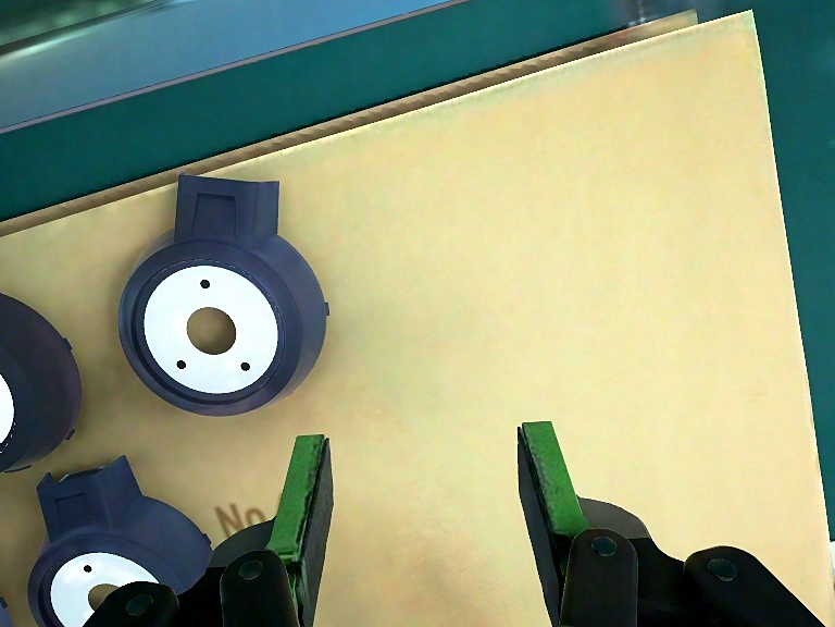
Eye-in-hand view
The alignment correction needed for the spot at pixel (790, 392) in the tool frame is 185 millimetres to the right and 59 millimetres down.
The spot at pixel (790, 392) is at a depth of 298 millimetres.
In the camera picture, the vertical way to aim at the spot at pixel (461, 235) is up.
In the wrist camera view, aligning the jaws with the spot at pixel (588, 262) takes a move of 81 millimetres to the right and 5 millimetres up.
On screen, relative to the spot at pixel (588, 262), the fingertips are lower.
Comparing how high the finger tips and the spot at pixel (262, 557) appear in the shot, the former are higher.
